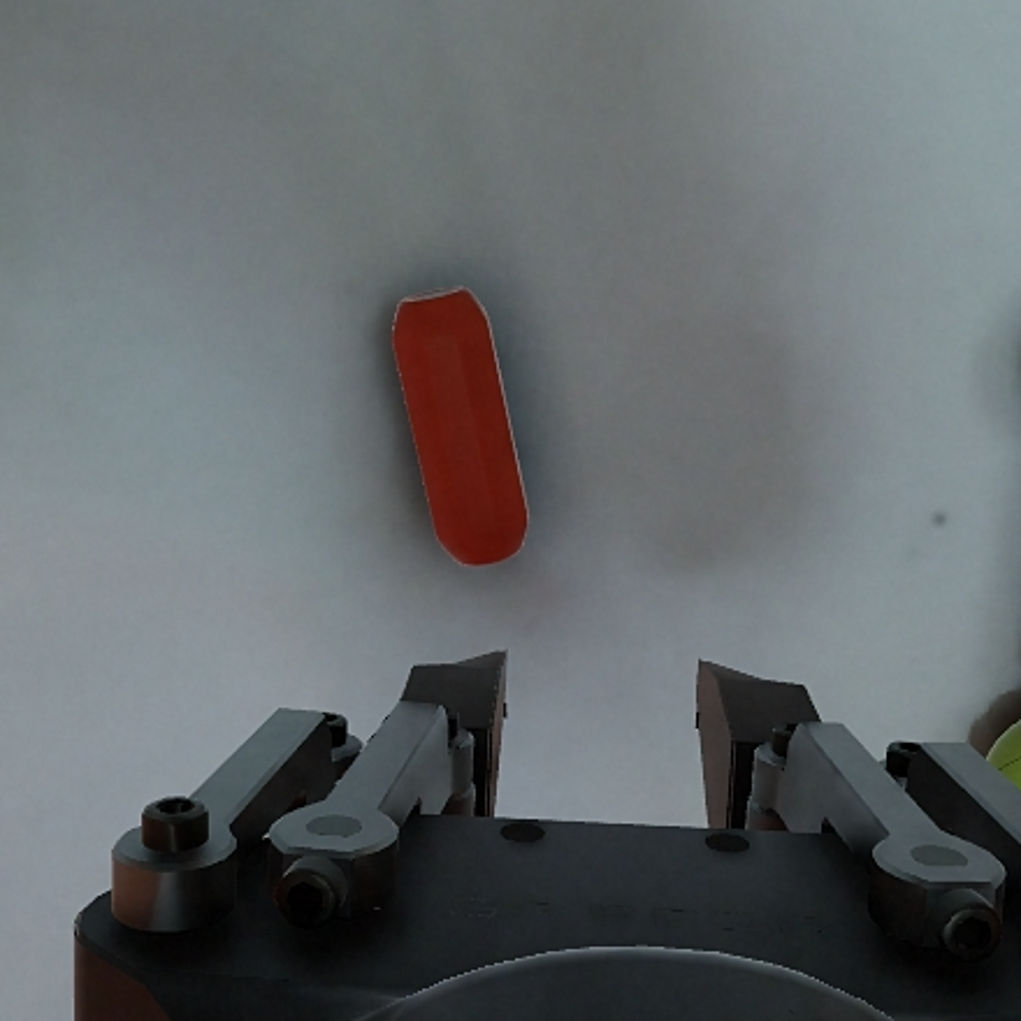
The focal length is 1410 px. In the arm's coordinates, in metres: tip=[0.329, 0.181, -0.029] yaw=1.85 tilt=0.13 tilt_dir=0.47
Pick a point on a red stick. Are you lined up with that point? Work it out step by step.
Red stick: at (469, 532)
Spot straight below the gripper: (588, 577)
Offset right in the picture ≈ -0.023 m
Offset up in the picture ≈ 0.014 m
Picture right, in the arm's axes = (cos(yaw), sin(yaw)) = (cos(1.85), sin(1.85)) = (-0.276, 0.961)
Picture up, in the arm's axes = (-sin(yaw), cos(yaw)) = (-0.961, -0.276)
Move = offset right × picture right + offset up × picture up = -0.023 × (-0.276, 0.961) + 0.014 × (-0.961, -0.276) = (-0.007, -0.026) m
Goal = tip + move = (0.329, 0.181) + (-0.007, -0.026) = (0.322, 0.155) m
Length of the move = √((-0.007)² + (-0.026)²) = 0.027 m
Lined up (within 0.02 m)? 0.027 ≥ 0.02, so no
